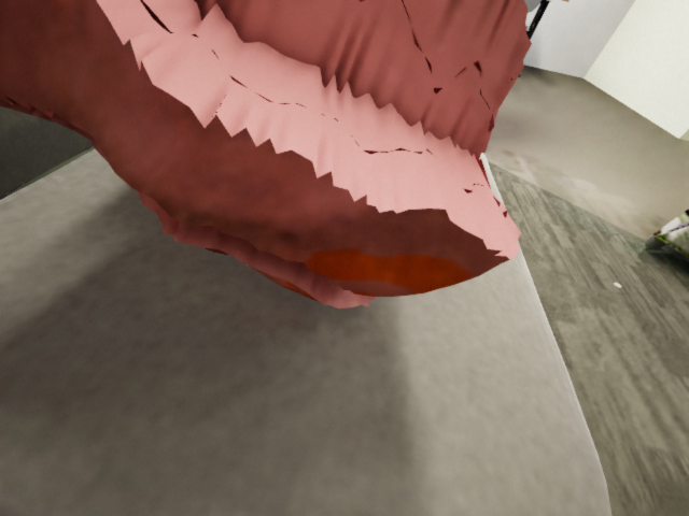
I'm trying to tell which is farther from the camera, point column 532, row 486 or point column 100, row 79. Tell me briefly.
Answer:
Farther: point column 532, row 486
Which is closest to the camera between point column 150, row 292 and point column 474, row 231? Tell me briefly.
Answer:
Point column 474, row 231 sits closer.
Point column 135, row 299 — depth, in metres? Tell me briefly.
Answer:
0.144 meters, roughly.
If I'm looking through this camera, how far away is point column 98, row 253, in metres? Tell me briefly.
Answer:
It's roughly 0.162 meters from the lens.
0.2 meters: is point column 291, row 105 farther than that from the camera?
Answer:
No.
